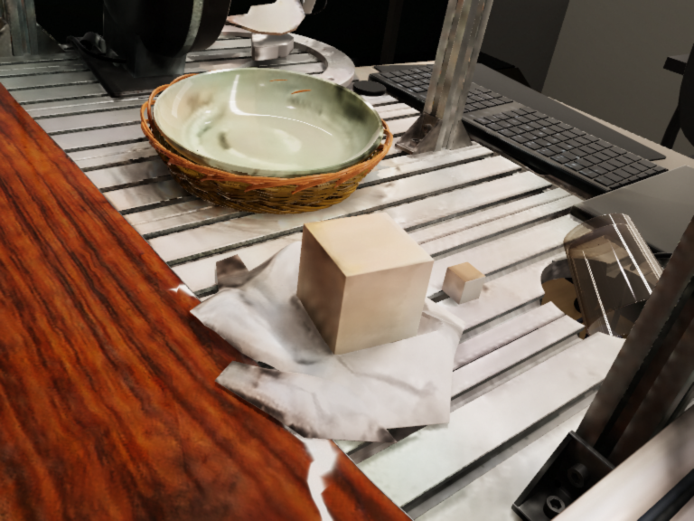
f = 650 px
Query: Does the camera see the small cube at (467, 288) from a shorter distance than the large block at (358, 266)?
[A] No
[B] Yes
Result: [A]
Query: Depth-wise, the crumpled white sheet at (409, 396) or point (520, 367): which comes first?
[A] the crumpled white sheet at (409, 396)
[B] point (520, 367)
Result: [A]
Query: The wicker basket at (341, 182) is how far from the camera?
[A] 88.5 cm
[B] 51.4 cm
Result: [B]
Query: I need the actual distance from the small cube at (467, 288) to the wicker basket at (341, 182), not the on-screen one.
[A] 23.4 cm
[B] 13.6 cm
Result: [B]
